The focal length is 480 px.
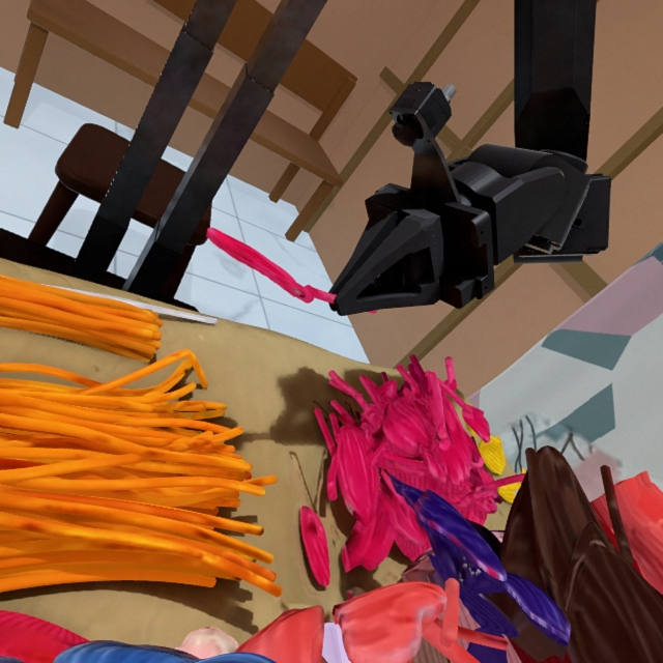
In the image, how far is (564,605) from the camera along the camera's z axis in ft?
0.80

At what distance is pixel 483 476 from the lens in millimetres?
443

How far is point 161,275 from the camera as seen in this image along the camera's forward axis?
0.84 meters

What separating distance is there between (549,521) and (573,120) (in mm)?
504

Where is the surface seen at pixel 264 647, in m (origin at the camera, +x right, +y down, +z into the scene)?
(-0.022, 0.106, 0.160)

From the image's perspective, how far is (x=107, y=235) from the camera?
777 millimetres

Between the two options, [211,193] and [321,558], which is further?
[211,193]

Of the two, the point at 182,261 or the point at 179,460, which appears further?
the point at 182,261

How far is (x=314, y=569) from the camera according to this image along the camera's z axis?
1.124ft

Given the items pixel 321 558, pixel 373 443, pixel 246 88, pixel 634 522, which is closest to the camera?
pixel 634 522

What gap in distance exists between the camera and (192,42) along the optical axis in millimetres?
620

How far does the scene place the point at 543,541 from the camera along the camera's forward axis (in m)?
0.26

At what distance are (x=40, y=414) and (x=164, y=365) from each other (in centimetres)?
8.7

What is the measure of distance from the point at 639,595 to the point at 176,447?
260mm

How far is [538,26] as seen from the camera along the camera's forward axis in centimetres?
53.2

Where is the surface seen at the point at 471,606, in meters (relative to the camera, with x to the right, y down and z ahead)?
(0.074, 0.145, 0.250)

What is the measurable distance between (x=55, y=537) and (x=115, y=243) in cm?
63.6
